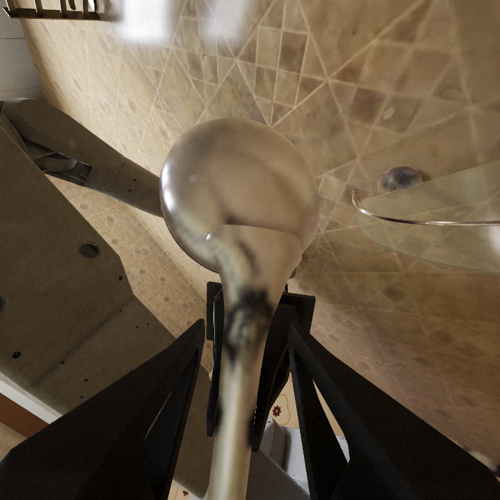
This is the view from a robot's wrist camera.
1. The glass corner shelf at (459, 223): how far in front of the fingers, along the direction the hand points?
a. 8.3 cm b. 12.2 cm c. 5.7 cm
a
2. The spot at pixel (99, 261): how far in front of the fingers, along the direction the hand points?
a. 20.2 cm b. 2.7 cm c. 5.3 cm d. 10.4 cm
a
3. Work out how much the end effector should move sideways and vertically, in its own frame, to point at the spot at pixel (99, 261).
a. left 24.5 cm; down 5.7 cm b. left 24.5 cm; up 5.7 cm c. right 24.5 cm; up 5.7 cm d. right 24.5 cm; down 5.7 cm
a
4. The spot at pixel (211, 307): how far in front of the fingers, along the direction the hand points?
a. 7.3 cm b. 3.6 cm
a
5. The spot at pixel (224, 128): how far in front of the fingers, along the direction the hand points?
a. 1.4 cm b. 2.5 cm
b
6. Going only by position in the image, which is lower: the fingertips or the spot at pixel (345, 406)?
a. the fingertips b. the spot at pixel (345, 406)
b
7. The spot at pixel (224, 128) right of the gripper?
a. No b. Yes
a
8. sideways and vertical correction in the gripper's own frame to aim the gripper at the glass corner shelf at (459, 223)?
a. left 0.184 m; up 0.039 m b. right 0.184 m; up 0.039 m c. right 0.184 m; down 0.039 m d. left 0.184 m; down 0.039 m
b
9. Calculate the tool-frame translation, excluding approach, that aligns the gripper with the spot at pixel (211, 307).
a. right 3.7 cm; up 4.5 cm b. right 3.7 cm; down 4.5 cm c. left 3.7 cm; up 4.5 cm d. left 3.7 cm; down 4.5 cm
d
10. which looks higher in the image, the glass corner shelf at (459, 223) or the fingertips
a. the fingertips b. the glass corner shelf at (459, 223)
b
